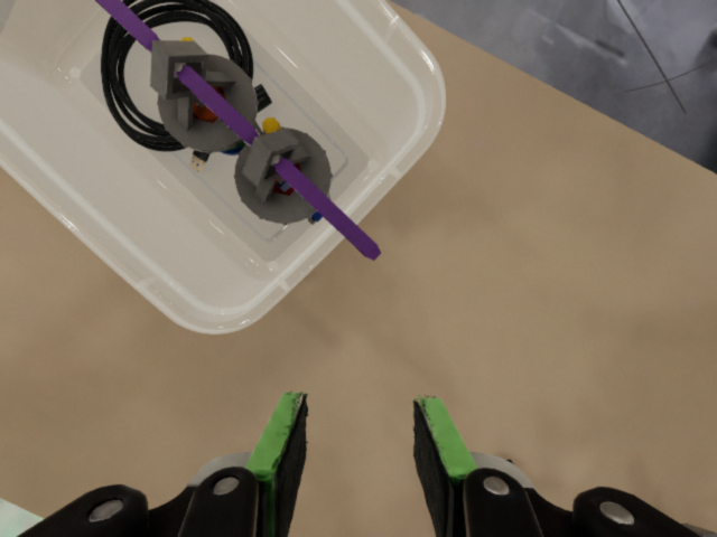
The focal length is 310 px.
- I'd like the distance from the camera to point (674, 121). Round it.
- Roughly 114 centimeters.
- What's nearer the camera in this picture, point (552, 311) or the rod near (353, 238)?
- The rod near (353, 238).
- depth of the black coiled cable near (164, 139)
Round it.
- Roughly 27 centimeters.
